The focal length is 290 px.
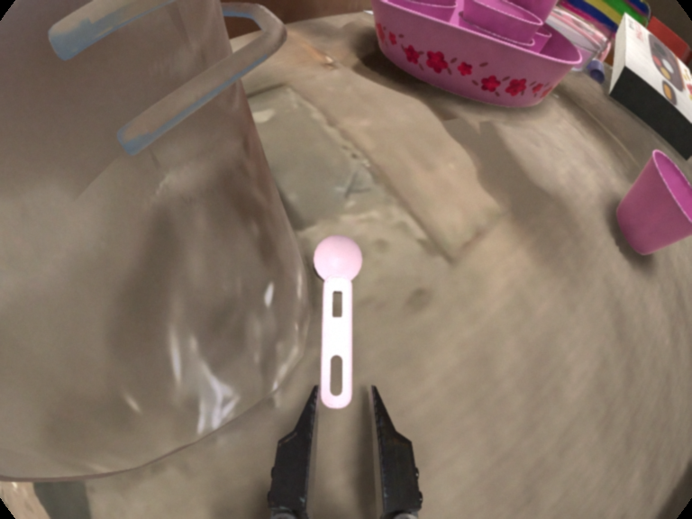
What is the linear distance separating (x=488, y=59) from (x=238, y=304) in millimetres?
254

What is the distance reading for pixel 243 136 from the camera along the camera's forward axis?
7.2cm

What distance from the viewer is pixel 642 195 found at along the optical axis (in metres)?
0.14

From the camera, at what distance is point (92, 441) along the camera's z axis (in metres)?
0.06

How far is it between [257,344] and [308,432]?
0.04 m

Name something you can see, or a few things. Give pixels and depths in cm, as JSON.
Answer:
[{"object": "flat carton", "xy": [623, 92], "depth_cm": 26.7}, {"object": "spoon", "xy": [336, 272], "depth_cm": 15.8}, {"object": "pink cup", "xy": [504, 19], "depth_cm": 15.6}]

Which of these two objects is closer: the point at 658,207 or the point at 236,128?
the point at 236,128

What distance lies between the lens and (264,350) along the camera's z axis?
0.346ft

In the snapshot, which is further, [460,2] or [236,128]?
[460,2]

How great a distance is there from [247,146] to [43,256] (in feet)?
0.20

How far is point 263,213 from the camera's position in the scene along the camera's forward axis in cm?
8.7

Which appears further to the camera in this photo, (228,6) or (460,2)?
(460,2)

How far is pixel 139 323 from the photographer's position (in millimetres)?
54

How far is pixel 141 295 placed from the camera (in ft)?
0.17

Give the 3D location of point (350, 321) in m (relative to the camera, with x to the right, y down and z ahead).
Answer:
(0.002, 0.031, 0.143)

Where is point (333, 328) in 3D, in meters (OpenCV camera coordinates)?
(-0.006, 0.035, 0.142)

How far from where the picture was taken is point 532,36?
0.17 metres
